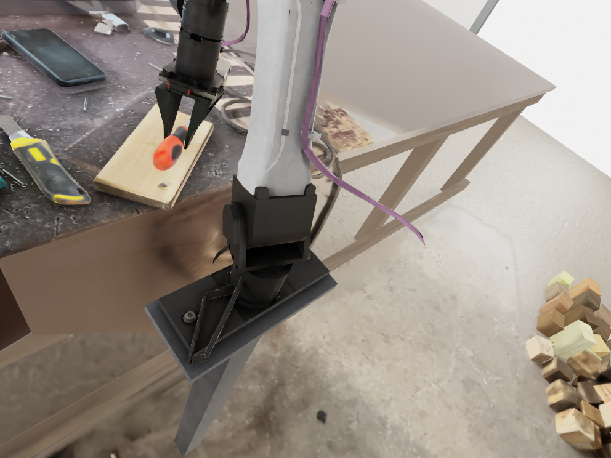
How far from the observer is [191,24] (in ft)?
1.554

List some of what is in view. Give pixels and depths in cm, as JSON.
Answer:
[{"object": "black phone", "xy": [63, 69], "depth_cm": 61.0}, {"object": "orange grey screwdriver", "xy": [162, 159], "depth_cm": 49.1}]

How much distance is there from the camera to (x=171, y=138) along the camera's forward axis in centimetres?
52.2

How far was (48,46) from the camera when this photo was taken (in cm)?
63.8

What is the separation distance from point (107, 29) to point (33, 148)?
43.6 centimetres

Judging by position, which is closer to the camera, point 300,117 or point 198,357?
point 300,117

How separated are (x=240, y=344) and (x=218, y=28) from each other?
0.415 m

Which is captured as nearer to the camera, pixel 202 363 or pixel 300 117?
pixel 300 117

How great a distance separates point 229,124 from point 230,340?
1.432 feet

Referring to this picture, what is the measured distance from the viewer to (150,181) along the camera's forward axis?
505 millimetres

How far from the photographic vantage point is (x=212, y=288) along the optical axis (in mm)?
415

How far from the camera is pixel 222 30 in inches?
19.54

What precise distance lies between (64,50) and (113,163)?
31.5 cm

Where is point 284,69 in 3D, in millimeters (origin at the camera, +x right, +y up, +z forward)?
(-16, 127, 283)

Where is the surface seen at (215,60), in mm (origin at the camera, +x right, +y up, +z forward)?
(-130, 243, 514)

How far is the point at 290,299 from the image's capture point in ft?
1.487

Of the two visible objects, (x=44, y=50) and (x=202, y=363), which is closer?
(x=202, y=363)

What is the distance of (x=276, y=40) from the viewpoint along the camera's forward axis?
0.905 feet
